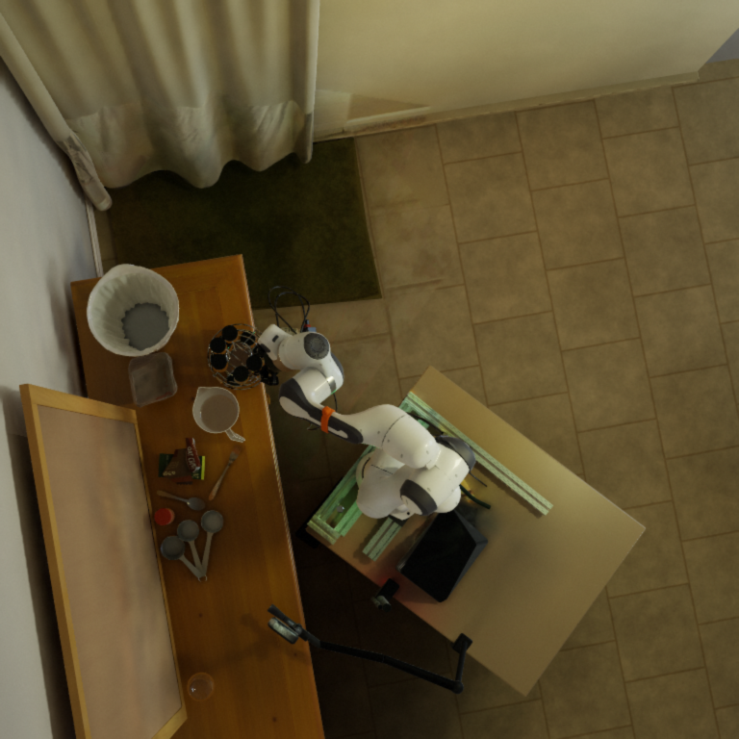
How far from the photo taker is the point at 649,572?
465.4 centimetres

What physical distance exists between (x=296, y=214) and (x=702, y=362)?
1.600 m

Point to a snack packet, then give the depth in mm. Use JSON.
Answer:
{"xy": [181, 461], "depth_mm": 3634}

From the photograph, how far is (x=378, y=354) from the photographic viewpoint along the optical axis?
467.4cm

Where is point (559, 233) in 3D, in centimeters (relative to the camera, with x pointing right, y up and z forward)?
(70.8, 50.7, 475.8)

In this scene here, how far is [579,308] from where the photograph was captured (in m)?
4.734

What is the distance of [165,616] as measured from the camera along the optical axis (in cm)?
364.1

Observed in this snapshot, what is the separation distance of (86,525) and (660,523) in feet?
8.047

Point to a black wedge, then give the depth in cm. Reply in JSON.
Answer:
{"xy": [451, 561], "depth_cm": 371.4}

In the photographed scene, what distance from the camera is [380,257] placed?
185.43 inches

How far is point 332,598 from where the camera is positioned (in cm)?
457.8

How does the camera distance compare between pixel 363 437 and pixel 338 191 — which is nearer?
pixel 363 437

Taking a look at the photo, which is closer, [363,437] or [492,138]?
[363,437]

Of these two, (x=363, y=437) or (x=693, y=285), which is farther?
(x=693, y=285)

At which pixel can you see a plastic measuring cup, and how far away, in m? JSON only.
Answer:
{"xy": [219, 418], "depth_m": 3.751}

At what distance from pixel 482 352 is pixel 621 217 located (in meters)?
0.733

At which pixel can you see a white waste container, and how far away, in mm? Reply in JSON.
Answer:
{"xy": [156, 315], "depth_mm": 3755}

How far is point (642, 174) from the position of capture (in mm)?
4798

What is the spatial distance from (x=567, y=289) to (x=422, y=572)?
1494mm

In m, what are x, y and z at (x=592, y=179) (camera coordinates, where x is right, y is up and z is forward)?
(0.834, 0.712, 4.785)

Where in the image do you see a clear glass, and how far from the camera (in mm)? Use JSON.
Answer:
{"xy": [202, 682], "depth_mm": 3670}

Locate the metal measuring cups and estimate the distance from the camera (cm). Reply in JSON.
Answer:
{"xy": [191, 533], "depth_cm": 371.3}

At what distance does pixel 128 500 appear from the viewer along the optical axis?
3431mm
